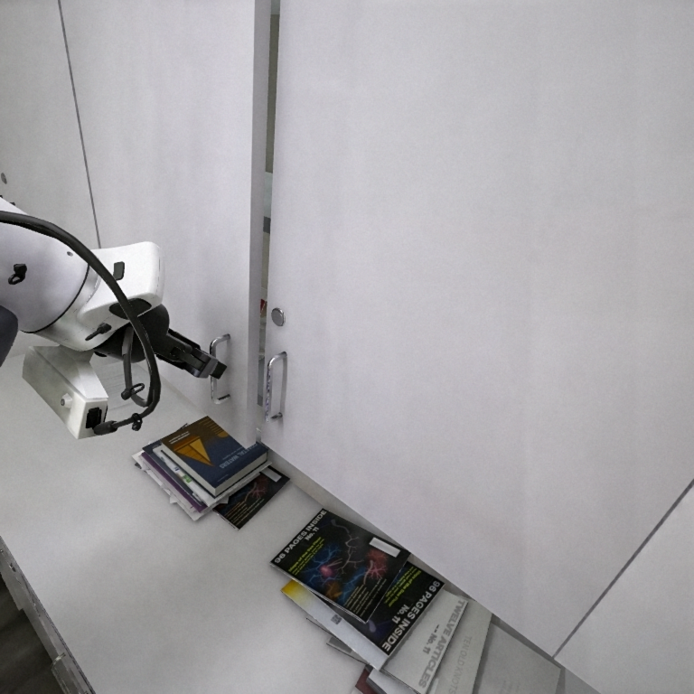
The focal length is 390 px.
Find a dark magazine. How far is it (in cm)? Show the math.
Pixel: (371, 568)
Edge pixels: (318, 594), (359, 526)
Span in the image = sqrt((359 - 318)**2 + (594 - 526)**2) = 79 px
Actual span ~ 19.7 cm
Depth = focal length * actual span / span in the image = 390 * 19.7 / 79 = 97.3 cm
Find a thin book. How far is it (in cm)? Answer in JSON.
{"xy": [175, 468], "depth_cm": 108.9}
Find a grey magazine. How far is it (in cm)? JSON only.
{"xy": [455, 681], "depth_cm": 70.0}
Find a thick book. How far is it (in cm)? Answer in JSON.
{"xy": [202, 456], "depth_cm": 108.9}
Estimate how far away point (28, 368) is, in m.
0.402
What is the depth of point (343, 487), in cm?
53.1
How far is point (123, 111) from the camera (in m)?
0.544
